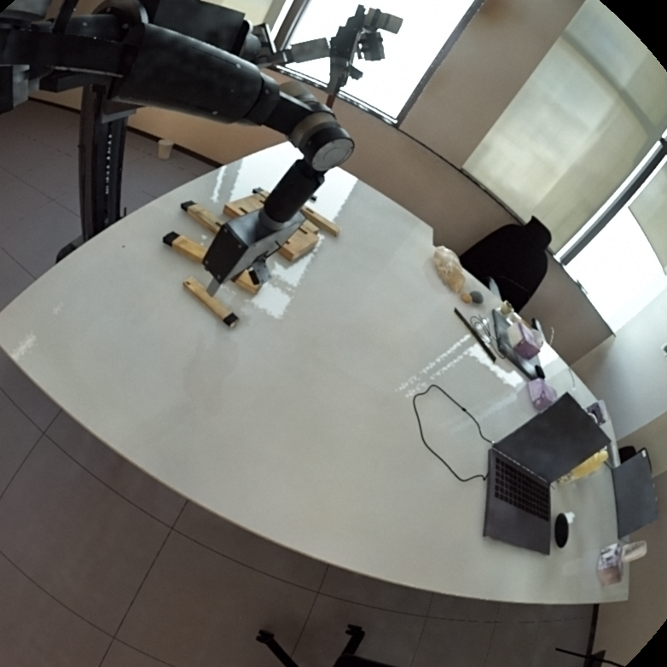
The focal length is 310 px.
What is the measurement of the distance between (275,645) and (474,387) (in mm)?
1050

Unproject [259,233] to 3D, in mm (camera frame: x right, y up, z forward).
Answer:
(-90, 125, 365)

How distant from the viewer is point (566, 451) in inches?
25.38

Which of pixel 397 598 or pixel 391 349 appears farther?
pixel 397 598

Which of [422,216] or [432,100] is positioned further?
[422,216]

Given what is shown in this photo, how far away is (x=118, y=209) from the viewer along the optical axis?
89.5 cm

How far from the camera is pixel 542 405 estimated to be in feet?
2.957

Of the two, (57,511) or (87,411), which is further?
(57,511)

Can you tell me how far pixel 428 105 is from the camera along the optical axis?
5.147 ft

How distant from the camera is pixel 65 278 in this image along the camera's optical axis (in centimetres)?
41.7

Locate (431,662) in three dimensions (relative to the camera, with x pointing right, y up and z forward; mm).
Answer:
(512, -1517, 818)

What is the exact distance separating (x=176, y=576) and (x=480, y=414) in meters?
1.086

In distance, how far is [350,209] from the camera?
1.065 m

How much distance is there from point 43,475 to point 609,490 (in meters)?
2.402

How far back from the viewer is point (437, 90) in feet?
4.868

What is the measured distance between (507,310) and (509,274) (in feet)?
2.981

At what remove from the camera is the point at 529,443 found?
0.647 metres
